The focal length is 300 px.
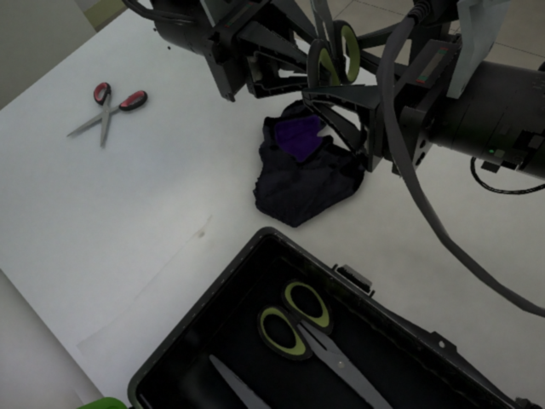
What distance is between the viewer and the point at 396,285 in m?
0.343

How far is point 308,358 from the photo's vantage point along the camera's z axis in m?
0.322

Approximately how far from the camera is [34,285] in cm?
41.6

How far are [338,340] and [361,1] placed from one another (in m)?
1.974

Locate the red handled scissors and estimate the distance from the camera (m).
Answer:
(123,106), 0.539 m

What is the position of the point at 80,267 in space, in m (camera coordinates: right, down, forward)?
(-0.266, 0.088, 0.417)

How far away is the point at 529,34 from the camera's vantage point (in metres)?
1.422

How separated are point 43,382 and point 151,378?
0.525 ft

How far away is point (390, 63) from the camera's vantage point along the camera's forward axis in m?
0.132

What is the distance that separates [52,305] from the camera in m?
0.398

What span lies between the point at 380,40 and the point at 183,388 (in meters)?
0.388

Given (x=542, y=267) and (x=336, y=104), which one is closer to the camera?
(x=336, y=104)

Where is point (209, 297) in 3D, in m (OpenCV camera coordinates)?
(-0.060, 0.089, 0.286)

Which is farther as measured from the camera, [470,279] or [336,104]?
[470,279]

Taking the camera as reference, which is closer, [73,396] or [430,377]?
[430,377]

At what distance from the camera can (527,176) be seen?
376mm

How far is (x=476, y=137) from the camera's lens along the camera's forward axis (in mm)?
183

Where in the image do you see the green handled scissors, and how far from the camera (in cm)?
(337, 31), 23.0 cm

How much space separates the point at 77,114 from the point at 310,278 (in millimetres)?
529
